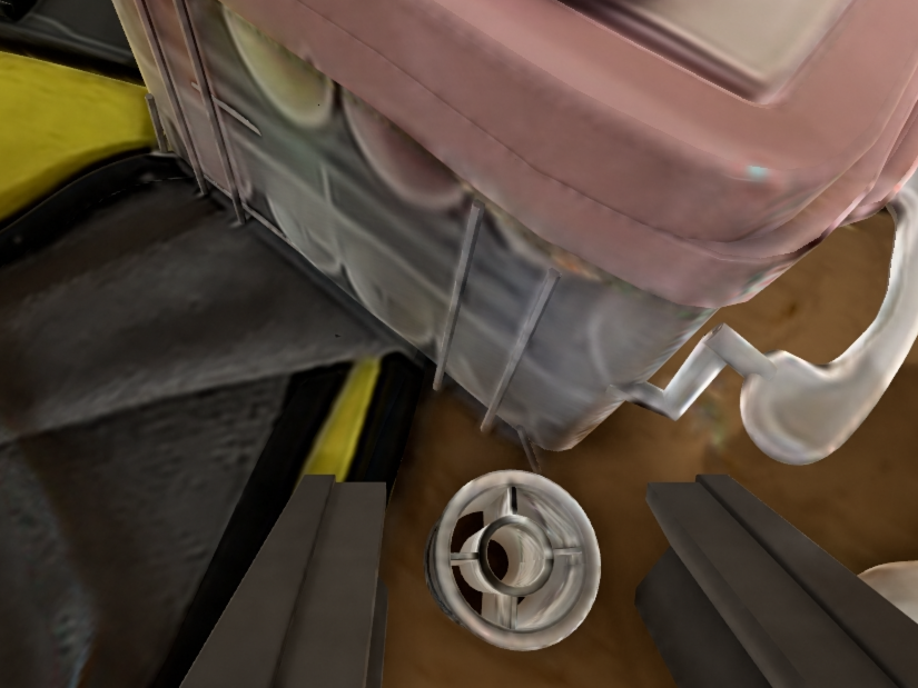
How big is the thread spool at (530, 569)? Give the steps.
Real size ≈ 2.4 cm
Edges: (442, 511), (590, 609)
Size in the image = √((590 - 442)² + (609 - 511)²) = 178 px
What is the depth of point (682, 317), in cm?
6.4
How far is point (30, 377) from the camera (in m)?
0.115
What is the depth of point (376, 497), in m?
0.077
